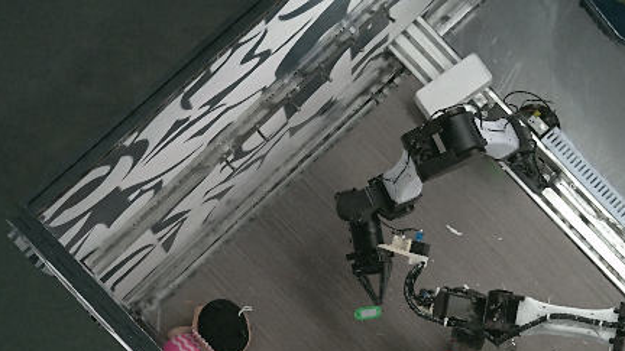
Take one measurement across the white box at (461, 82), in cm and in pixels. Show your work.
Physical size ≈ 14.9 cm
Edge pixels: (421, 111), (485, 66)
Size in the image = √((485 − 421)² + (111 − 66)²) = 78 px
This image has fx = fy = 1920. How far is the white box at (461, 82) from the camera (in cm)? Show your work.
Depth = focal length × physical size ÷ size in the image = 1920 × 14.9 ÷ 78 = 366.8 cm
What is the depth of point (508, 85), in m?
3.755
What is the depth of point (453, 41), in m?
3.764
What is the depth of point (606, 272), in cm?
371.9
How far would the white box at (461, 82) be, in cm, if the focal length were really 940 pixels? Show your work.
Depth = focal length × physical size ÷ size in the image = 940 × 14.9 ÷ 78 = 179.6 cm
